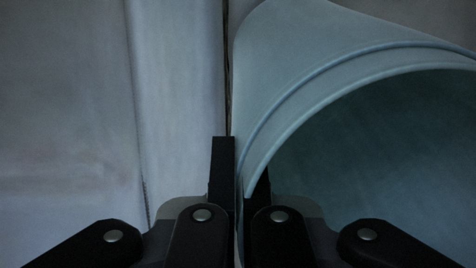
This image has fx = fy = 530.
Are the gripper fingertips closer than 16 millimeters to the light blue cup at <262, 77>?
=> No.
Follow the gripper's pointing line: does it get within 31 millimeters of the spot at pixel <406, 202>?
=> No.
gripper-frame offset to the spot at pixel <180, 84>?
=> Left 28 millimeters, down 11 millimeters, forward 96 millimeters.
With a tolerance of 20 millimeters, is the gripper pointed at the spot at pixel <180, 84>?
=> No.
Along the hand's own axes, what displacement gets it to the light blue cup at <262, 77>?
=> Right 7 millimeters, up 27 millimeters, forward 8 millimeters.
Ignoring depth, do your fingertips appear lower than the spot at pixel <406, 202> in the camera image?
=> No.
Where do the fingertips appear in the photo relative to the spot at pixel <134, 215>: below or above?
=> Above.
